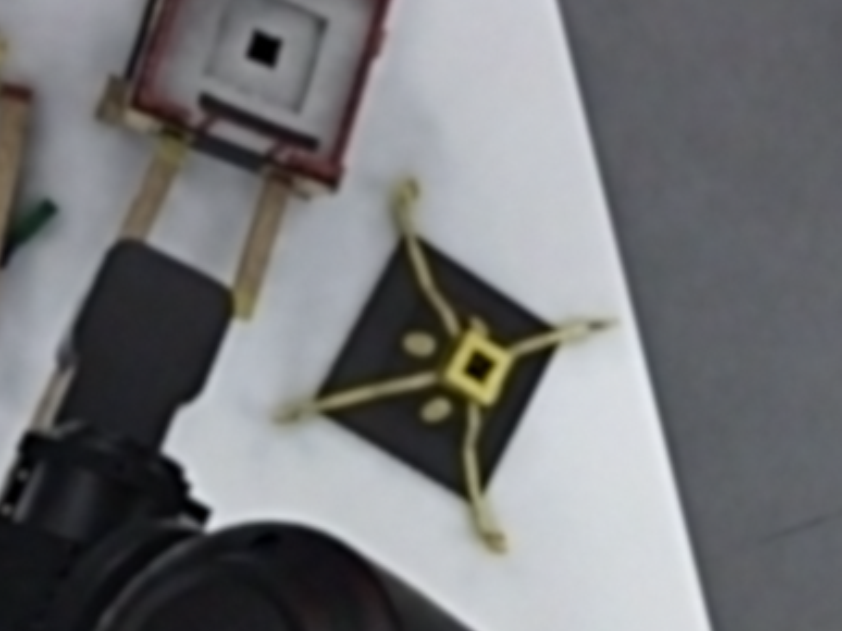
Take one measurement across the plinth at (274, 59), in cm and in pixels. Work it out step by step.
Real span ≈ 11.5 cm
Edge pixels: (152, 20), (365, 88)
Apparent span = √((365 − 152)² + (88 − 20)²) = 224 px
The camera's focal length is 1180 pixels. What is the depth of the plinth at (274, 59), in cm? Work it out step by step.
Depth = focal length × real span ÷ apparent span = 1180 × 11.5 ÷ 224 = 60.6 cm
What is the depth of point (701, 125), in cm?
177.0
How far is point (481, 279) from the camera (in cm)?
74.8
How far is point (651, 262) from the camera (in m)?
1.737
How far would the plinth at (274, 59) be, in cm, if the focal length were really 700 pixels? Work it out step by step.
Depth = focal length × real span ÷ apparent span = 700 × 11.5 ÷ 224 = 35.9 cm
